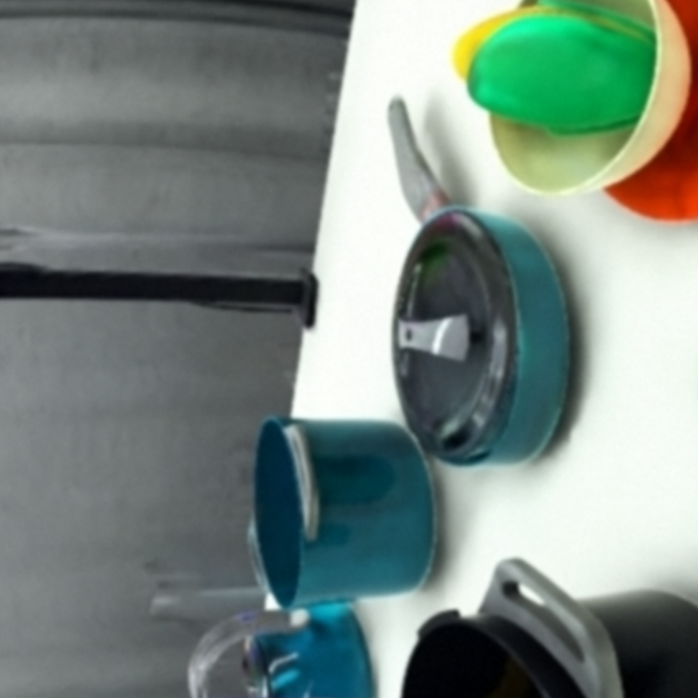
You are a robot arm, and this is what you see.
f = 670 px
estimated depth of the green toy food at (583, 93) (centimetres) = 18.1
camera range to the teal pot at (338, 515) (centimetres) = 33.5
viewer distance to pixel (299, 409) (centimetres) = 62.0
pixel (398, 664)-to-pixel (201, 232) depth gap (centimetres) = 62.9
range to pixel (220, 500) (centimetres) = 126.4
